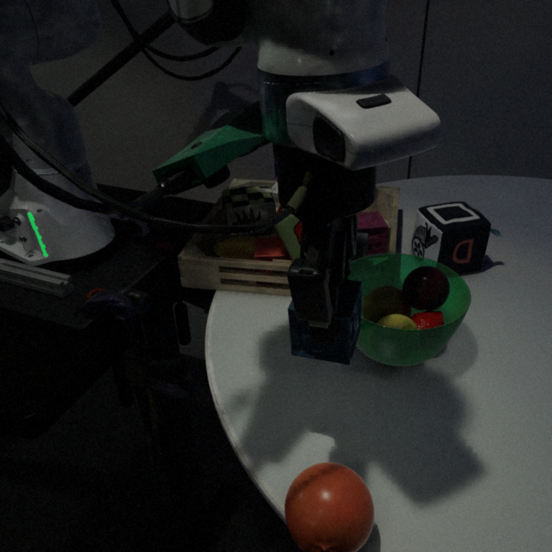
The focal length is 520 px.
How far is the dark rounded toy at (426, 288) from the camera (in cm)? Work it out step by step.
True size ≈ 5.4 cm
Edges: (402, 288), (449, 288)
Size in pixels = 449 - 402 = 47 px
Depth = focal length × true size / size in pixels = 520 × 5.4 / 47 = 59.7 cm
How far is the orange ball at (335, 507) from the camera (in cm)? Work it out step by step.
True size ≈ 7.0 cm
Edges: (284, 507), (373, 507)
Size in pixels = 373 - 284 = 89 px
Depth = focal length × true size / size in pixels = 520 × 7.0 / 89 = 40.9 cm
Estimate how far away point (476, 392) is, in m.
0.57
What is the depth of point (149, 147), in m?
1.75
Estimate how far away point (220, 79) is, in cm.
152.3
